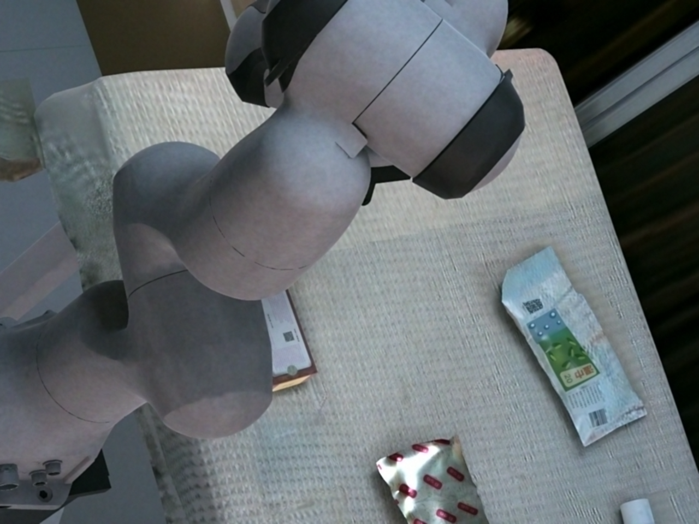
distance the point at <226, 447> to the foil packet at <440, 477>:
0.23 m
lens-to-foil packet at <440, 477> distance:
2.78 m
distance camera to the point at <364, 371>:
2.83 m
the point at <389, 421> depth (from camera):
2.82 m
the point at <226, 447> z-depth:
2.71 m
